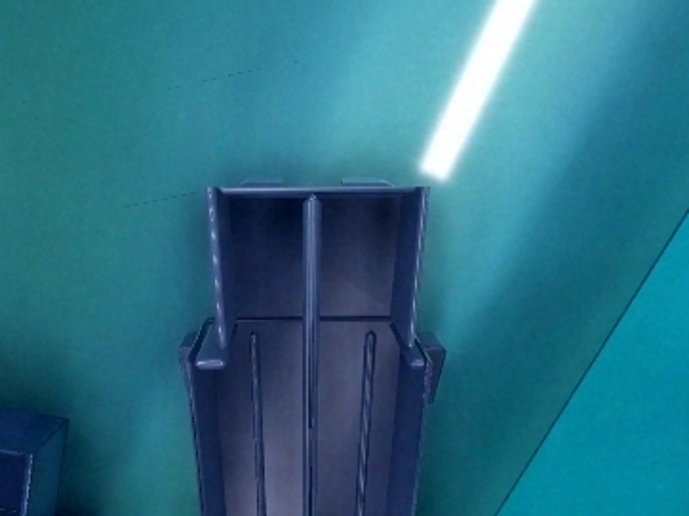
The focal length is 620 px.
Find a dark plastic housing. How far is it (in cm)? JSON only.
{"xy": [278, 478], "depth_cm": 15.1}
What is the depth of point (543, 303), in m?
0.139
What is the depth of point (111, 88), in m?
0.123
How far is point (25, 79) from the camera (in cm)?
12.2
